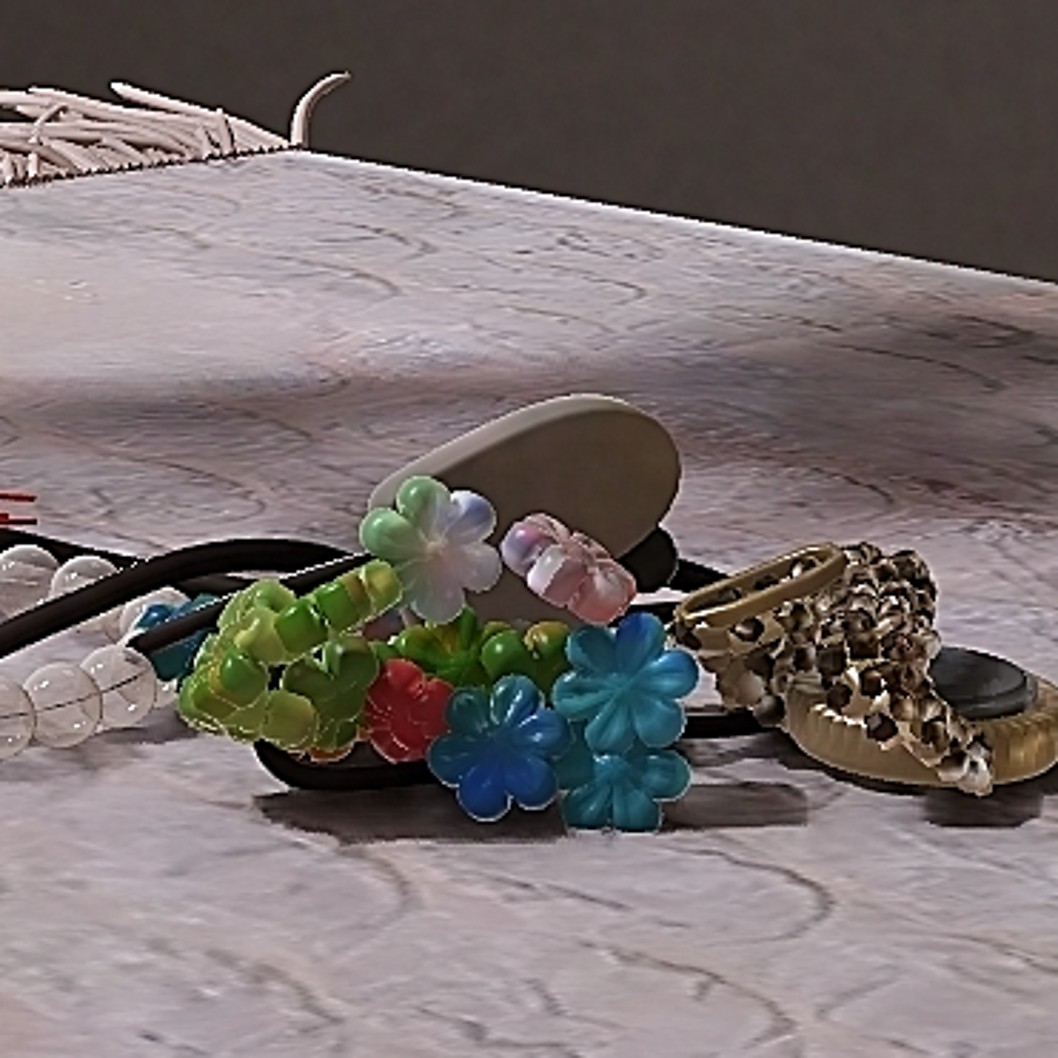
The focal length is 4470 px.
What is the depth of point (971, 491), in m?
0.53
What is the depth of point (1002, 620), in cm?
47.5
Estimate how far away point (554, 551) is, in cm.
40.3
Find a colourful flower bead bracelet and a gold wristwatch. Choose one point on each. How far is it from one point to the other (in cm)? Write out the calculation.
Colourful flower bead bracelet: at (383, 685), depth: about 41.1 cm
Gold wristwatch: at (859, 603), depth: about 41.7 cm
Gap in the image plane: about 4.5 cm
Depth gap = 41.7 - 41.1 = 0.6 cm
Total distance = sqrt(gap in the image plane^2 + depth gap^2) = sqrt(4.5^2 + 0.6^2) = 4.5 cm
